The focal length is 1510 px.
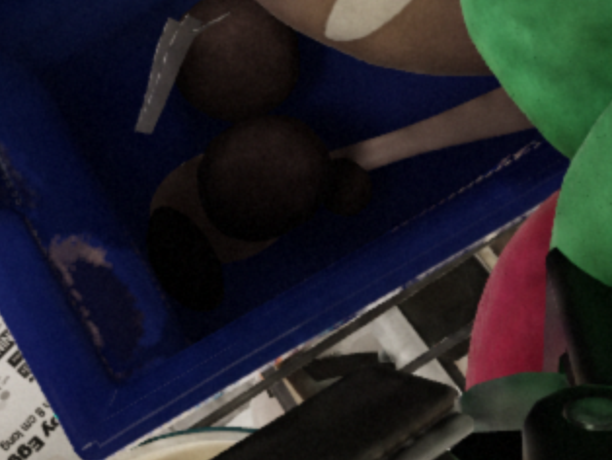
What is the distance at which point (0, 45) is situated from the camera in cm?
42.3

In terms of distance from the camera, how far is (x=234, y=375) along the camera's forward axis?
32.6cm

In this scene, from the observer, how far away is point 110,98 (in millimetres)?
461

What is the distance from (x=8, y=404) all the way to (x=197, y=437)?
0.08m

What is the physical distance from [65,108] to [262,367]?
162 mm

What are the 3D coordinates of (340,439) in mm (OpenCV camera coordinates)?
(3, 16, 116)

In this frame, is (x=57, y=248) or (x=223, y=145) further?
(x=223, y=145)

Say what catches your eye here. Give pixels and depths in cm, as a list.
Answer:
- dark brown plush toy (281, 176): 41.5 cm
- pale brown utensil (486, 114): 44.8 cm

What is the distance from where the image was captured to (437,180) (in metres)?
0.45

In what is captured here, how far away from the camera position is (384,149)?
44.5cm

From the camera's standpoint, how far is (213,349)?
32.7cm

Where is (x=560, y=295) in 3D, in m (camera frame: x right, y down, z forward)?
(0.026, 0.007, 0.156)

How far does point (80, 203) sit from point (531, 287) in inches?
9.42

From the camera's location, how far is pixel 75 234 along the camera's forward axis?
0.38 meters

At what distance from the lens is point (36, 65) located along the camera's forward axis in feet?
1.49

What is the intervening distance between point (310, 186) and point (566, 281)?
0.864 ft

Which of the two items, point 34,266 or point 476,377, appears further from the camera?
point 34,266
